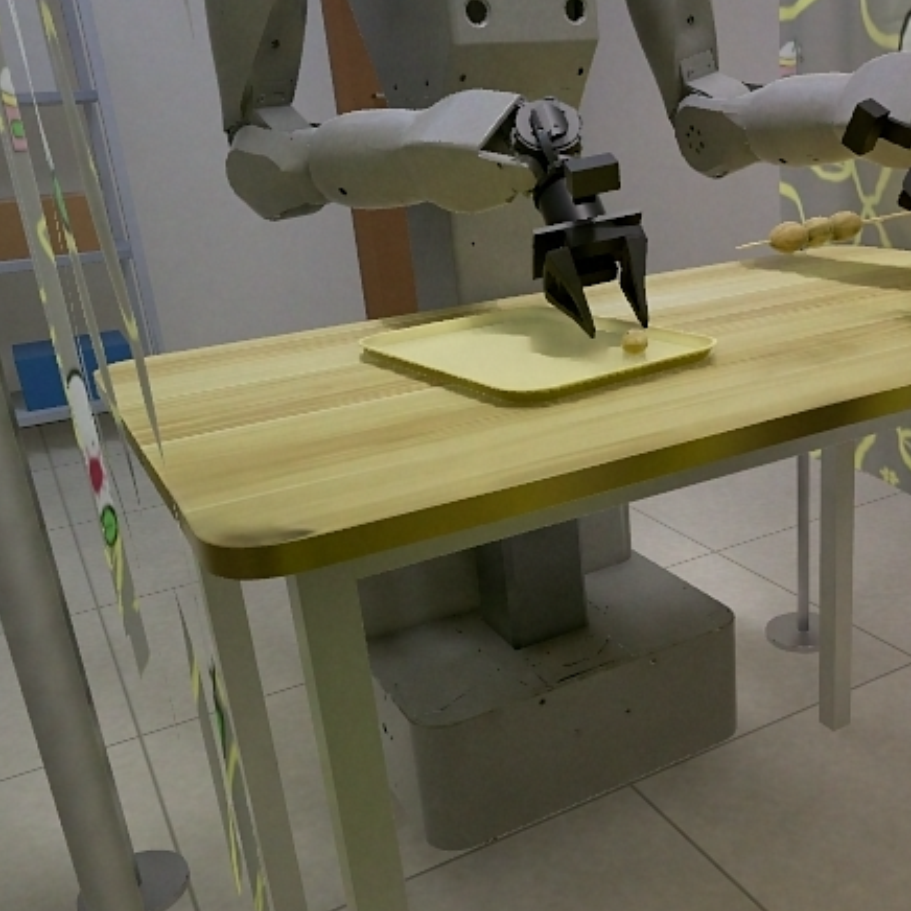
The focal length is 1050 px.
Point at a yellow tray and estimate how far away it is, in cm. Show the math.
Pixel: (502, 352)
Edge pixels: (405, 368), (705, 335)
Apparent span = √((705 − 405)² + (368 − 335)²) = 302 px
Actual span ≈ 26.6 cm
Depth = focal length × actual span / apparent span = 1050 × 26.6 / 302 = 92.5 cm
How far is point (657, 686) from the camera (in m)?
1.452
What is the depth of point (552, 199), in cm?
96.3
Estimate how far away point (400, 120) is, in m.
1.095
